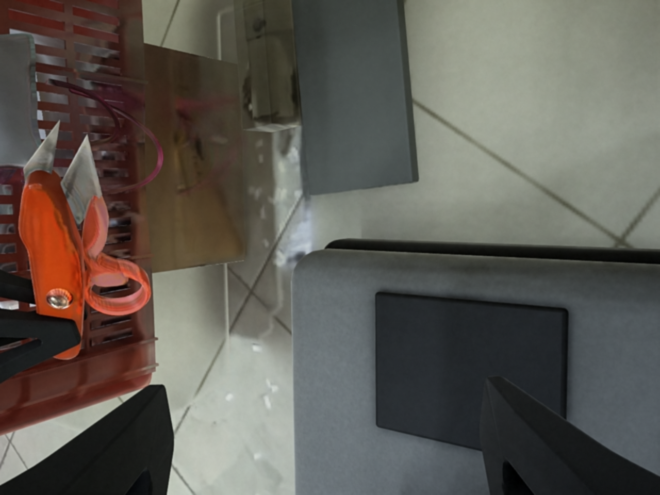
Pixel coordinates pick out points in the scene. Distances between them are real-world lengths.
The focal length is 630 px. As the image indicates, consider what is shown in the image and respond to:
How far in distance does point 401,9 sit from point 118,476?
2.758 ft

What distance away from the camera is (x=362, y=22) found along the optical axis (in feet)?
2.833

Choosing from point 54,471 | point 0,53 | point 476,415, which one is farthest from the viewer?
point 476,415

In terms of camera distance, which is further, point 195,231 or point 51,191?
point 195,231

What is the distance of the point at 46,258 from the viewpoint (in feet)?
0.834

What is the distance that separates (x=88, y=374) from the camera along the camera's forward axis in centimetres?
70.8

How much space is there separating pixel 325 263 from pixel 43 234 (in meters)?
0.494

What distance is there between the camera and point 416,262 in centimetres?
66.7

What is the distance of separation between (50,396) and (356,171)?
0.480 metres

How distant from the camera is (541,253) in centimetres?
66.7

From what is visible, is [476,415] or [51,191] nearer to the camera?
[51,191]

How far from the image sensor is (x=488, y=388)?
0.359 feet

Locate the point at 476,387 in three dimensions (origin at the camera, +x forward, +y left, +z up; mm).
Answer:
(613, -143, -137)

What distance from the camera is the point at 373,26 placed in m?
0.854

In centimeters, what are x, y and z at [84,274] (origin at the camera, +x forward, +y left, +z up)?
(27.4, 10.7, -1.2)

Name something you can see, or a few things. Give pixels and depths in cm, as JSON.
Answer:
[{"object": "orange scissors", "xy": [67, 271], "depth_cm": 26.1}]

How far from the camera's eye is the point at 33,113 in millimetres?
564

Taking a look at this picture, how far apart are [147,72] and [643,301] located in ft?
2.213
